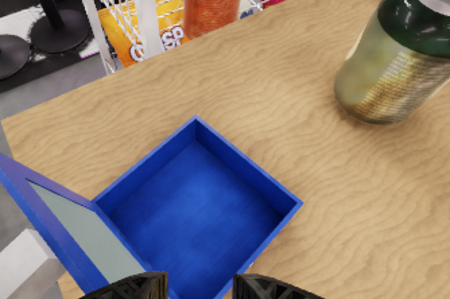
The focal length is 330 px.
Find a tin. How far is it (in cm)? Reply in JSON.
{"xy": [193, 193], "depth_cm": 23.9}
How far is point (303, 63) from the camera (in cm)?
30.8
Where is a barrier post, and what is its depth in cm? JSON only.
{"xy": [61, 24], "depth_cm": 160.5}
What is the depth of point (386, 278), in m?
0.21
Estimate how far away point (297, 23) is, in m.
0.34
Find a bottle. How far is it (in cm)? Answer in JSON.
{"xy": [439, 35], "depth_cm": 19.3}
